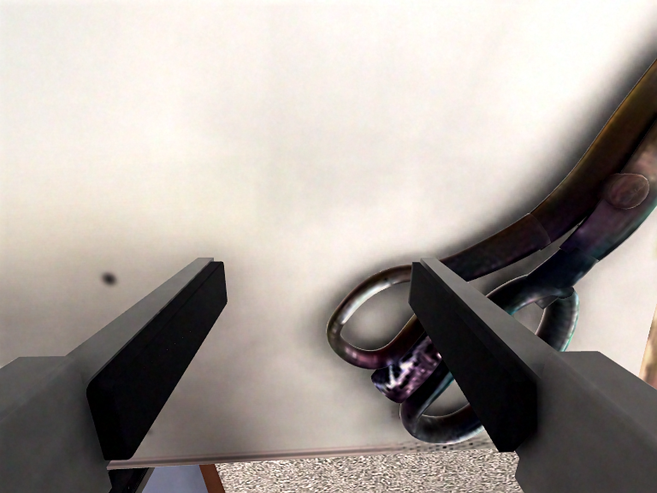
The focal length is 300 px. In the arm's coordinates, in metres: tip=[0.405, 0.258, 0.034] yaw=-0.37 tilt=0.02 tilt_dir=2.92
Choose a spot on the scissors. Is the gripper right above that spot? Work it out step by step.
Scissors: pixel (624, 191)
Going straight down, the gripper lands at: (319, 243)
Gap right in the picture: about 0.095 m
Gap up in the picture: about 0.024 m
Picture right, in the arm's axes = (cos(yaw), sin(yaw)) = (cos(-0.37), sin(-0.37)) = (0.932, -0.362)
Picture up, in the arm's axes = (-sin(yaw), cos(yaw)) = (0.362, 0.932)
Move = gap right * picture right + gap up * picture up = 0.095 * (0.932, -0.362) + 0.024 * (0.362, 0.932) = (0.097, -0.012) m
Target = tip + move = (0.405, 0.258) + (0.097, -0.012) = (0.502, 0.246) m
Length of the move = sqrt(0.097^2 + (-0.012)^2) = 0.098 m
Lined up (within 0.02 m)? 0.098 >= 0.02, so no
